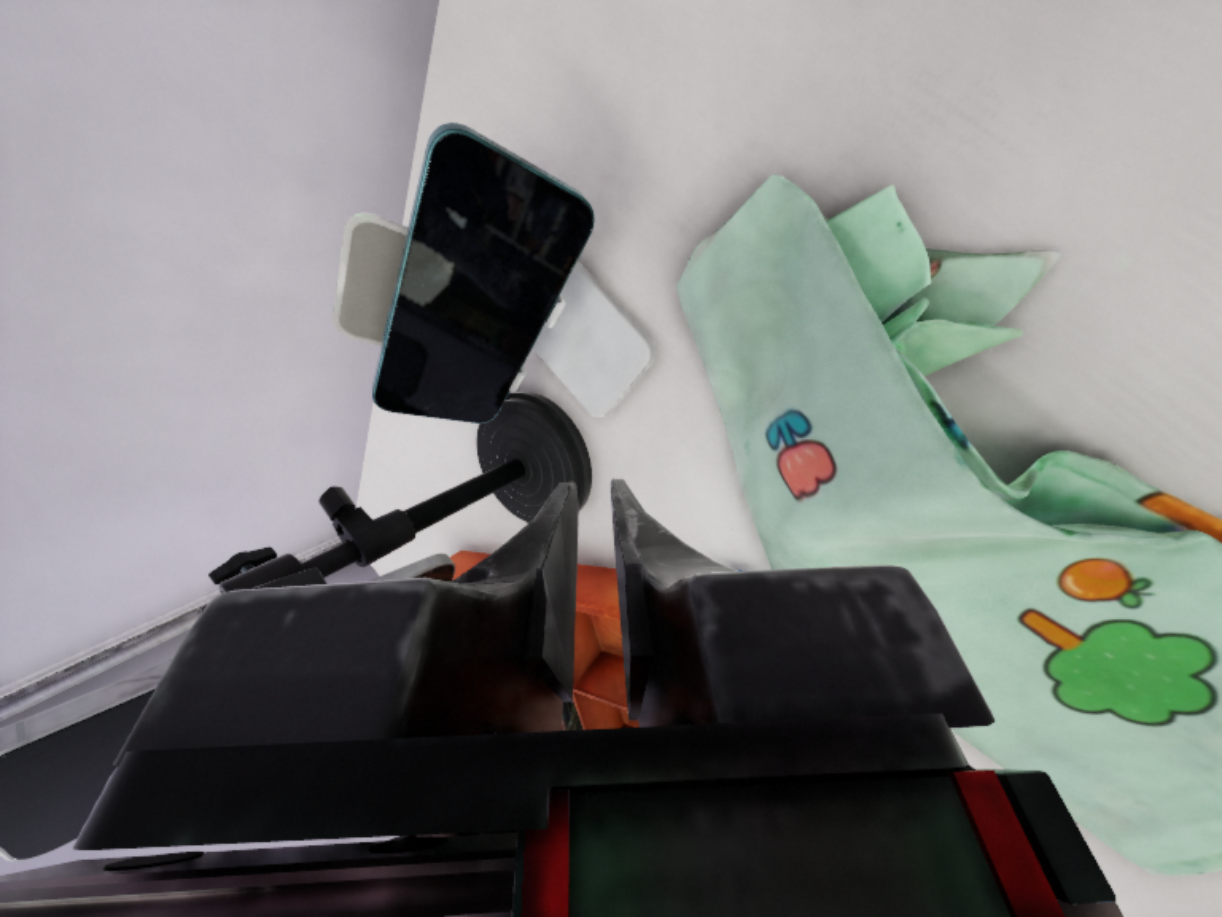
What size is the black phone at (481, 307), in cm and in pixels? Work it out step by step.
Actual span ≈ 14.4 cm
Edges: (456, 420), (517, 154)
Span in pixels = √((517 − 456)² + (420 − 154)²) = 273 px
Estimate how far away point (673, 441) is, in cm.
25.7
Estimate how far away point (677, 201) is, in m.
0.208
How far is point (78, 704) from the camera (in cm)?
11.7
